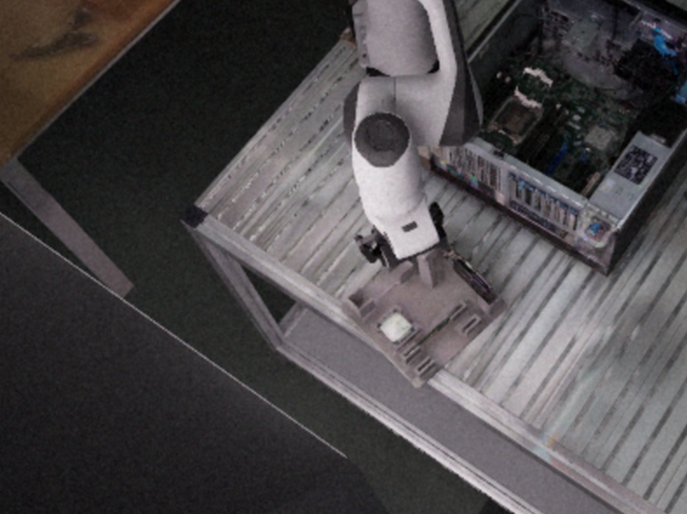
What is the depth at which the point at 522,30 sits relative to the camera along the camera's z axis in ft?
5.87

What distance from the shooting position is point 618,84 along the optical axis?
68.73 inches

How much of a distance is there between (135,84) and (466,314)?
174.6 cm

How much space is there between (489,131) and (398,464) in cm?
99.9

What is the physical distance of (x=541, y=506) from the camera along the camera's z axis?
2.11 m

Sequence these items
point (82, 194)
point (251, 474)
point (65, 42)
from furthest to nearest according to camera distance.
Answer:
point (82, 194), point (65, 42), point (251, 474)

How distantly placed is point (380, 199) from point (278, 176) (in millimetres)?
628

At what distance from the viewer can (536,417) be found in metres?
1.52

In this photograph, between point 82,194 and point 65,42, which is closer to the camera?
point 65,42

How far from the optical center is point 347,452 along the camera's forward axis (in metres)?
2.39

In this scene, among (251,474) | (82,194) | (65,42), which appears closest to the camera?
(251,474)

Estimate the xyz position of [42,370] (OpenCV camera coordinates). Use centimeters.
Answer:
(-22.8, 8.8, 74.7)

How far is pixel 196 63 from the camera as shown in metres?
2.99

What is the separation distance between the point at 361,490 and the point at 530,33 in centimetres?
134.6

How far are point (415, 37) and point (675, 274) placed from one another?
64.8cm

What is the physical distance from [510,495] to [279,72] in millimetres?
1510

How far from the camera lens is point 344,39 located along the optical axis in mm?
1893

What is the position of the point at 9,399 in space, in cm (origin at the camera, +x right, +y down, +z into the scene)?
(-25.9, 11.3, 76.6)

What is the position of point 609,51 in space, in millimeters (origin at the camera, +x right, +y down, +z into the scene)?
(510, -396, 1722)

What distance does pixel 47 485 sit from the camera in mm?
756

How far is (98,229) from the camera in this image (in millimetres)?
2785
